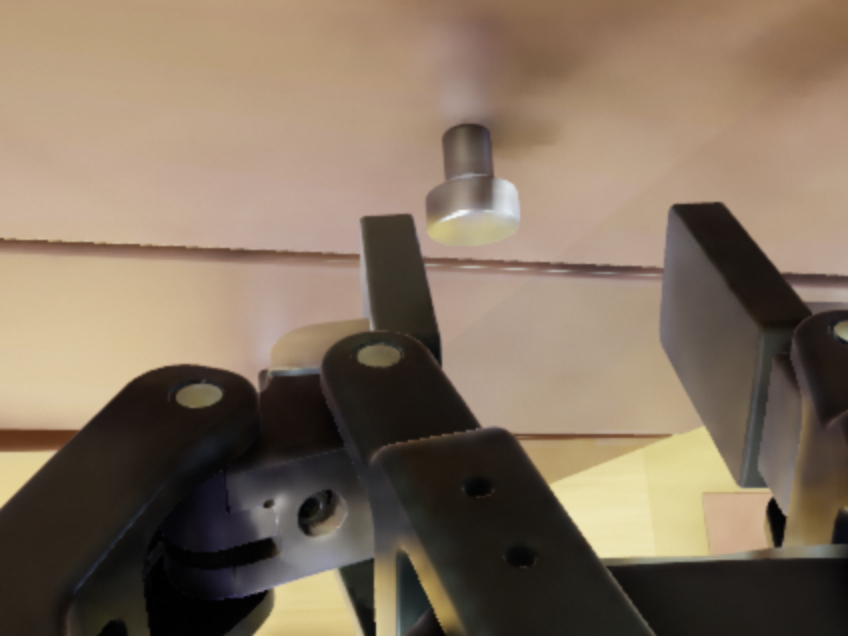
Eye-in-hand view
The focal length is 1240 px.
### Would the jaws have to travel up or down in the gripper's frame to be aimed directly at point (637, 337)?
down

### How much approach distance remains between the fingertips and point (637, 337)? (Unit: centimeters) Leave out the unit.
12.8

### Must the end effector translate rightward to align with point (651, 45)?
Yes.

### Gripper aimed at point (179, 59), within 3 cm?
No.

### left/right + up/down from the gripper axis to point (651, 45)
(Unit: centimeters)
1.6 right, 2.8 up

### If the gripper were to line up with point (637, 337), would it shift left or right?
right

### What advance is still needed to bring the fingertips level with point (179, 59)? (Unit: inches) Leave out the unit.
0.5

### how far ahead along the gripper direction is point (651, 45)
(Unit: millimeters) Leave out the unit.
15

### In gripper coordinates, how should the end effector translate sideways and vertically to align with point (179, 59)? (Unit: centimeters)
4.9 left, 2.7 up

